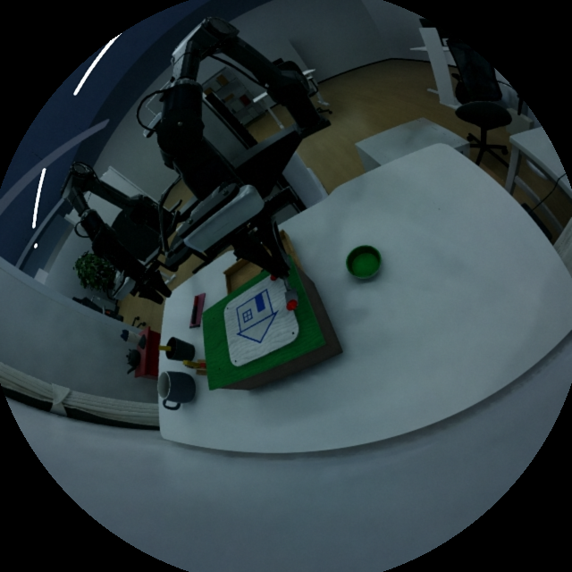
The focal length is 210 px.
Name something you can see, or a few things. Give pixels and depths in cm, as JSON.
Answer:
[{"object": "chest", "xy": [315, 342], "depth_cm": 26.8}, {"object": "drawing", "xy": [271, 325], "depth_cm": 31.3}, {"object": "grey cup", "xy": [182, 389], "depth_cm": 45.6}, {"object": "dark container", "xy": [183, 352], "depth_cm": 52.3}, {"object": "dish", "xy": [368, 256], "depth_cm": 39.6}]

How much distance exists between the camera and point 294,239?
1.747 ft

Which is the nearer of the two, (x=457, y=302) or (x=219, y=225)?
(x=219, y=225)

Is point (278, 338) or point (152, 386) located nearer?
point (278, 338)

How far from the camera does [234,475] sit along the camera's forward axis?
9.25 inches

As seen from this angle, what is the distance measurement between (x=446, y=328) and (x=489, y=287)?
117mm

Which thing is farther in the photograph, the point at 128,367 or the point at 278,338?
the point at 128,367

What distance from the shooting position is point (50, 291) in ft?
2.522

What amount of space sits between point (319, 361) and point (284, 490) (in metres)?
0.226

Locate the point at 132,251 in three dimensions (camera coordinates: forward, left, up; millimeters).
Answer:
(1453, 1334, 299)

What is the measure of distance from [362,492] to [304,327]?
0.225 m

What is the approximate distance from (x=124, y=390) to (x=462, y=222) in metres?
1.926

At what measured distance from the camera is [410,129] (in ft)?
2.922

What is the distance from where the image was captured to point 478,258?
26.7 cm

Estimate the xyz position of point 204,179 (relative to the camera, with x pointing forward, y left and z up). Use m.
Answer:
(0.202, 0.092, 0.121)

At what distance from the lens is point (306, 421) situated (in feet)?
1.068

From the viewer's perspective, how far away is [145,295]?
46.1 centimetres

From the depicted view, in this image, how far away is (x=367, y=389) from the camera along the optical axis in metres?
0.299
